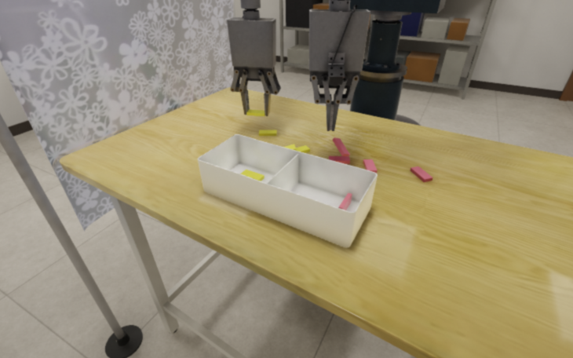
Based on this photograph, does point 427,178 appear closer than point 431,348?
No

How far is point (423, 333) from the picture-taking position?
1.167ft

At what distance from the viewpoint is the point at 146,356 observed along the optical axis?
1.055 meters

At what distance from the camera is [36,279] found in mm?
1322

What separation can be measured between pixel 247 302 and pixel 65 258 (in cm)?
88.6

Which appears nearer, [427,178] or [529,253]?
[529,253]

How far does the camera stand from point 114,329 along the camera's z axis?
1.028 m

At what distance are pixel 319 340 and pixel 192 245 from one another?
73.0 cm

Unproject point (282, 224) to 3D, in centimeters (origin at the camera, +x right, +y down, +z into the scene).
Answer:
(-0.6, 7.6, 50.9)

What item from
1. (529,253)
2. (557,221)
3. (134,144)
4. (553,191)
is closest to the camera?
(529,253)

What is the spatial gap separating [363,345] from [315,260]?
0.813 meters

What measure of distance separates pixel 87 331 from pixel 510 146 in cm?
146.8

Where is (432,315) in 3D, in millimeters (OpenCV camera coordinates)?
(179, 167, 374)

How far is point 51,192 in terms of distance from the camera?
1.834 metres

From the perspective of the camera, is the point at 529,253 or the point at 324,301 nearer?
the point at 324,301

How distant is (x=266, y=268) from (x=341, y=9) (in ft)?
1.371

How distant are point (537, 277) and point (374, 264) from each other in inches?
8.63

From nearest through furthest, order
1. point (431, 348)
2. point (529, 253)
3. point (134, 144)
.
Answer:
point (431, 348) < point (529, 253) < point (134, 144)

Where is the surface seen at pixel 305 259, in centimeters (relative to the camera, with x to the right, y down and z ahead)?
(2.8, 11.8, 44.8)

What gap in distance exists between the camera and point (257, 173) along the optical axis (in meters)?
0.618

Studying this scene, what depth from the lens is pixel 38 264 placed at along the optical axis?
1389 mm

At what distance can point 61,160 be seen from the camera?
689 mm

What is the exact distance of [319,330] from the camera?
1122 mm
